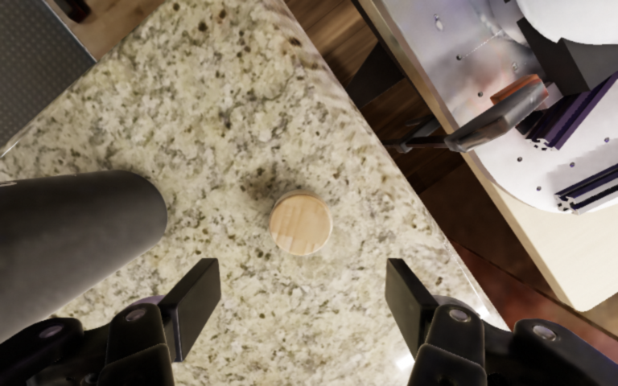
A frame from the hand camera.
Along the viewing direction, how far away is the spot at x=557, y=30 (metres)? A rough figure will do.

0.19 m.

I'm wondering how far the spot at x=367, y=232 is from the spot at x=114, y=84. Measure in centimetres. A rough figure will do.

23 cm.

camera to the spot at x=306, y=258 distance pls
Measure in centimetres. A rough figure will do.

22 cm.

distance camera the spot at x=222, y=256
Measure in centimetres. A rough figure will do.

21 cm.

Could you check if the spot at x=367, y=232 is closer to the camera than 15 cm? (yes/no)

No.

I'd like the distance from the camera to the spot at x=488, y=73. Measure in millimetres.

234 mm.

